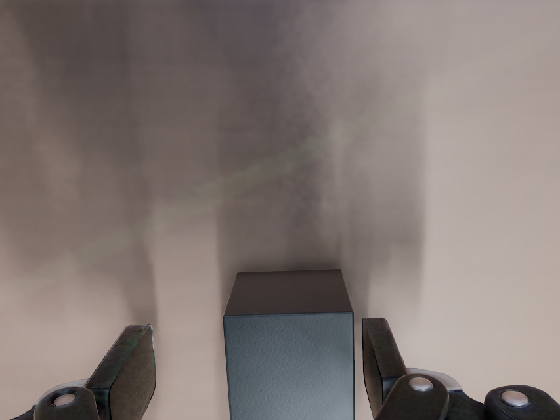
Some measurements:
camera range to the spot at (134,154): 16.1cm
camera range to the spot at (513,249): 16.5cm
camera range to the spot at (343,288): 15.0cm
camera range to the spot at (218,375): 17.8cm
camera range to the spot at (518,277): 16.7cm
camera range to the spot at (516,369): 17.4cm
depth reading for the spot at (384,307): 17.1cm
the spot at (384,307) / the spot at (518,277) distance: 4.6cm
